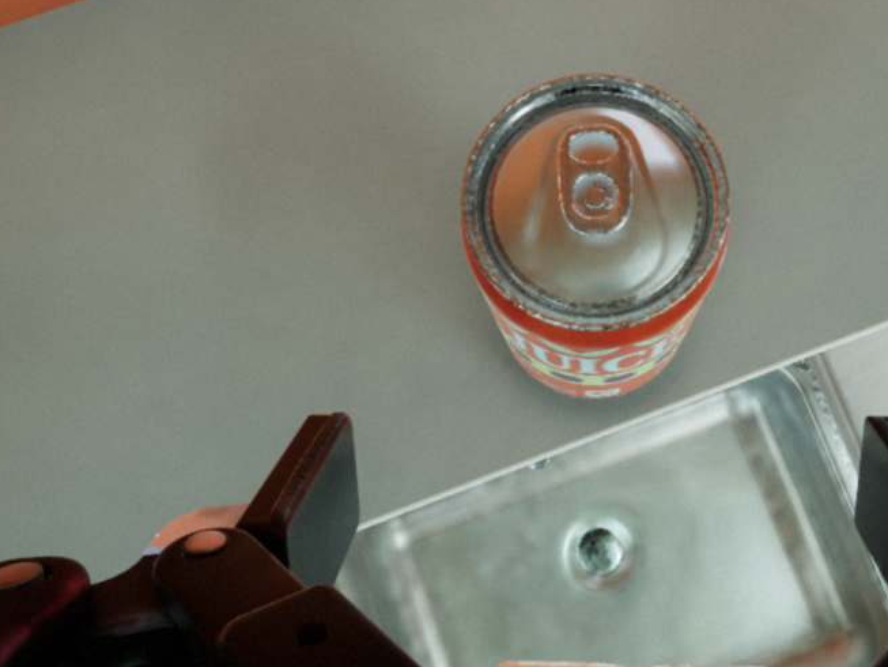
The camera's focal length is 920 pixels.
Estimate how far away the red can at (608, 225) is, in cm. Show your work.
Actual size: about 5.5 cm
Edges: (481, 290), (724, 168)
Size in the image = sqrt((724 - 481)^2 + (290 - 168)^2) = 272 px
Distance = focal length * actual size / size in the image = 920 * 5.5 / 272 = 18.6 cm
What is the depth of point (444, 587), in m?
0.86
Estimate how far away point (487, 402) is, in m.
0.28
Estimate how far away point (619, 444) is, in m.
0.88
